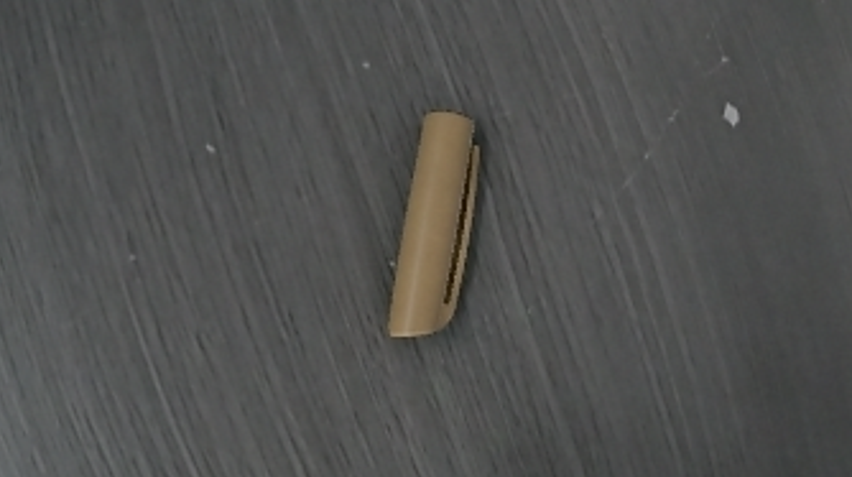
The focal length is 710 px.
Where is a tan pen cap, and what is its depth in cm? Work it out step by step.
Location: (427, 248)
Edges: (419, 336), (456, 112)
Size in the image = √((456 − 419)² + (336 − 112)²) = 227 px
Real size ≈ 5.7 cm
Distance = focal length × real size ÷ size in the image = 710 × 5.7 ÷ 227 = 17.8 cm
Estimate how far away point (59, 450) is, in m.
0.15
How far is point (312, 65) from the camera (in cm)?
17.5
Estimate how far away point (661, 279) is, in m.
0.21
